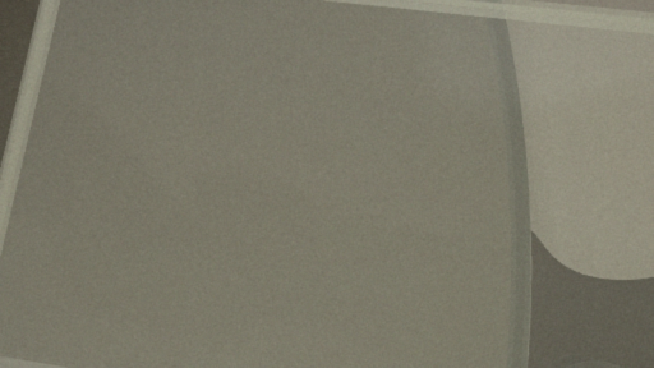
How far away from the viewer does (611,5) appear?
1.663 ft

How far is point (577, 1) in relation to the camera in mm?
513

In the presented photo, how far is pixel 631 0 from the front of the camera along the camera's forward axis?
499 mm
